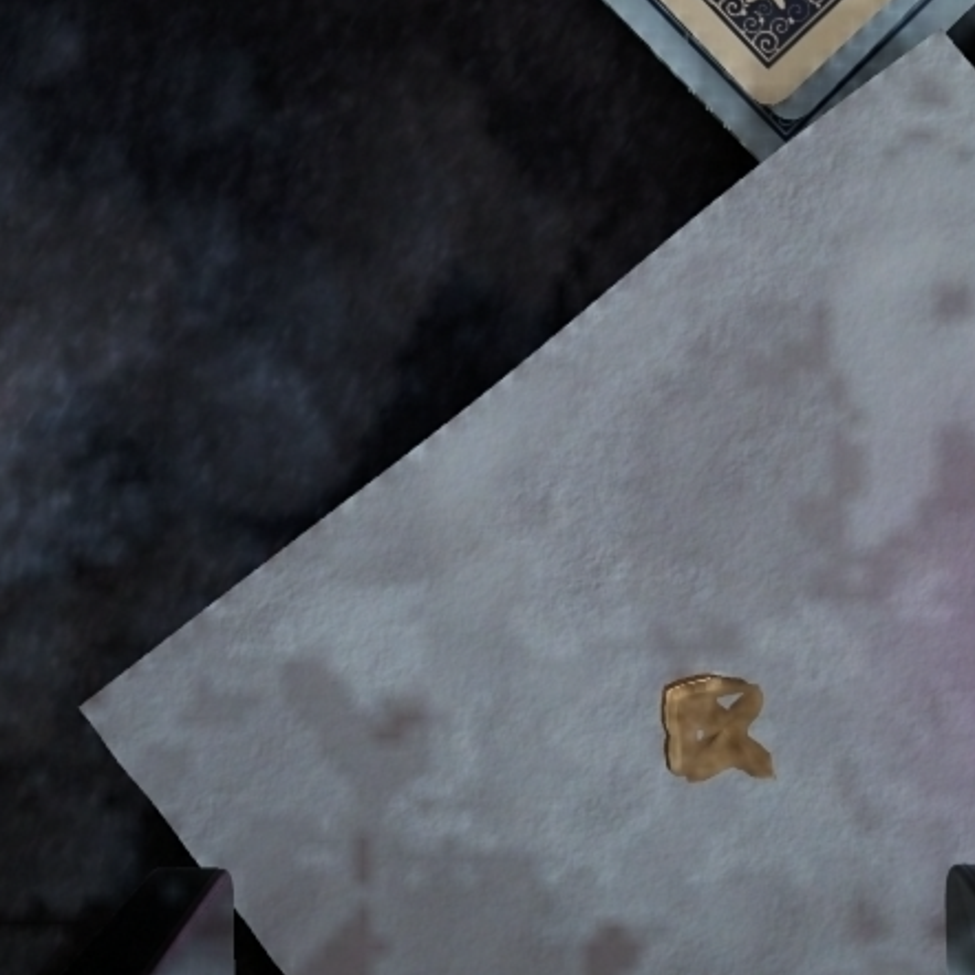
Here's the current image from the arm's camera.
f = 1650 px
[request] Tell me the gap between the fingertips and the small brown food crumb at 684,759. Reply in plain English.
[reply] The small brown food crumb at 684,759 lies roughly 3.2 inches from the fingertips.
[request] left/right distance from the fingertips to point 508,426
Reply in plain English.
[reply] The sideways correction needed to align the end effector with point 508,426 is 0.5 inches left.
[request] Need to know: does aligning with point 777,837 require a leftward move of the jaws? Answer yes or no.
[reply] no
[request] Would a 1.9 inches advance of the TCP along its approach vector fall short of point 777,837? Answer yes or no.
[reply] yes
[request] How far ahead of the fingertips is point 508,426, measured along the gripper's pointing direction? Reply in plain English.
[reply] The fingertips would come level with point 508,426 after a forward move of 3.2 inches.
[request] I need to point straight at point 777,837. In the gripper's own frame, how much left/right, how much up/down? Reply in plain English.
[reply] The sideways and vertical offset from the gripper's axis to point 777,837 is 1.1 inches right and 0.5 inches down.
